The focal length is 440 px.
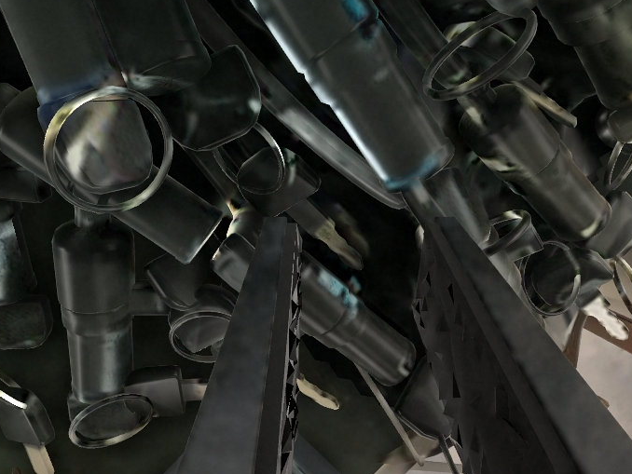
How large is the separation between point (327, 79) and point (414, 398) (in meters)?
0.102

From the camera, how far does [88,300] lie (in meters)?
0.121

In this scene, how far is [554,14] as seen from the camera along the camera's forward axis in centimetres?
9.4

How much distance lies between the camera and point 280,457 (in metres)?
0.044

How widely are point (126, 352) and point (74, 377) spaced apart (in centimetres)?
1.7

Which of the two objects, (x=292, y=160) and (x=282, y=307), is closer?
(x=282, y=307)

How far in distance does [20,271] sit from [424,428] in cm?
13.2

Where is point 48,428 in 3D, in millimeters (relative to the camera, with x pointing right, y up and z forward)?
(-86, -62, 143)

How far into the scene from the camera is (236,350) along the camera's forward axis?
52 mm

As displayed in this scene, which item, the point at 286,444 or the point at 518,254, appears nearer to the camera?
the point at 286,444

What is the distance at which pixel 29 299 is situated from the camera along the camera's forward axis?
0.140m

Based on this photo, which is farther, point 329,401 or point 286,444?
point 329,401

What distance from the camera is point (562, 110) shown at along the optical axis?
128 mm

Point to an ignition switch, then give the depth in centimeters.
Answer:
[99, 267], 11.9 centimeters

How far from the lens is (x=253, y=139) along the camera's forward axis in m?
0.128

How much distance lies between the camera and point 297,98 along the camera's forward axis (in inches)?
4.64

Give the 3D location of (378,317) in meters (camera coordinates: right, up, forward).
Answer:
(0.021, -0.027, 0.148)

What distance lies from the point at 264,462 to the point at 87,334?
0.106 m
